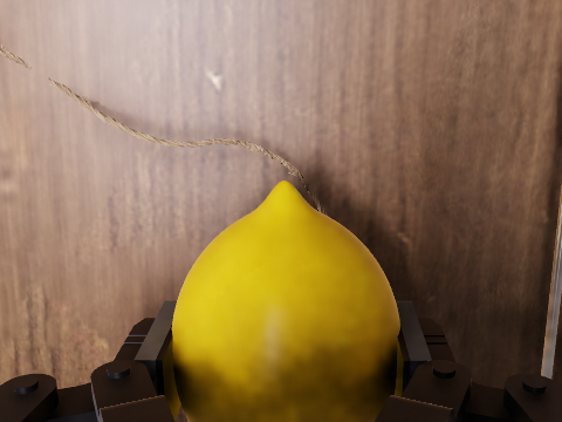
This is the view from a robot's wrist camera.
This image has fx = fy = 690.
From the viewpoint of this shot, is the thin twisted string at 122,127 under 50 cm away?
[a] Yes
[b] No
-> [a]
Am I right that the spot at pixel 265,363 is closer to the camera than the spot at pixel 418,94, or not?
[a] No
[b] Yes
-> [b]
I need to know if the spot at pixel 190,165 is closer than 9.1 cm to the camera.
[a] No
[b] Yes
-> [a]
